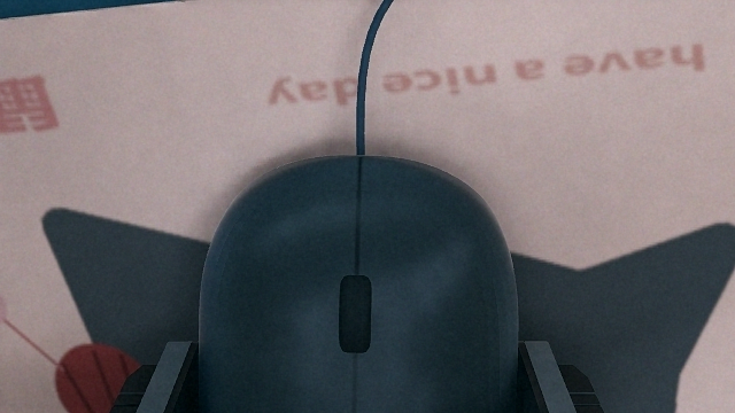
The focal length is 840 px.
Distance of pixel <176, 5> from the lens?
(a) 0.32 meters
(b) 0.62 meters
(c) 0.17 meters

c

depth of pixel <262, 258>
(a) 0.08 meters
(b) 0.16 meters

b

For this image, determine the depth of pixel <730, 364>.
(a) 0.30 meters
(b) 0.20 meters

b

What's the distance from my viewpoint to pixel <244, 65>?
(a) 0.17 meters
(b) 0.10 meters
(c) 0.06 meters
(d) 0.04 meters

a

